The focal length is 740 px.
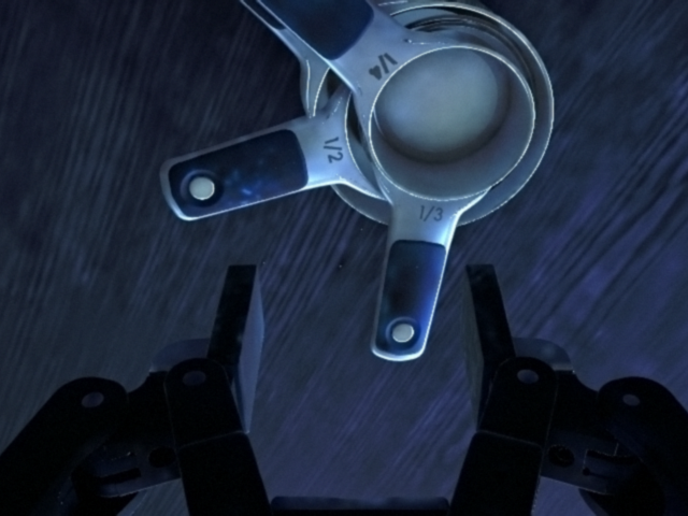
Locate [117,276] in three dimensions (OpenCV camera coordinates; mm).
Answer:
(-107, 9, 355)

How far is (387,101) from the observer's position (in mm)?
282

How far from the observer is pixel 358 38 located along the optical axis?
242 millimetres

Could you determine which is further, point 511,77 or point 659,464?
point 511,77

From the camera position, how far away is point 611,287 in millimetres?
360

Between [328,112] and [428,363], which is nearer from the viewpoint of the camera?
[328,112]

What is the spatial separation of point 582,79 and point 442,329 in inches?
5.50

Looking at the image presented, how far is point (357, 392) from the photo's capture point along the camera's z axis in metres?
0.397

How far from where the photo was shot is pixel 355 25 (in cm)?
24.0

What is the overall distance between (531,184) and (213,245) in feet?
0.486

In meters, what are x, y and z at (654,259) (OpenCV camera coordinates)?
(0.149, 0.001, 0.352)

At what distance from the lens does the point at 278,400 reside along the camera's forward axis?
1.311 ft

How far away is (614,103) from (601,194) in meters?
0.043

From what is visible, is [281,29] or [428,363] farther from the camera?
[428,363]

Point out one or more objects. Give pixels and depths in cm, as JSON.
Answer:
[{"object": "metal measuring cup", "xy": [255, 170], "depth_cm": 26.5}]

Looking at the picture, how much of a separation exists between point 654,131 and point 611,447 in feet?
0.712

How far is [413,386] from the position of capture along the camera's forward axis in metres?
0.395

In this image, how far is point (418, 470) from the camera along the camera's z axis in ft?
1.414
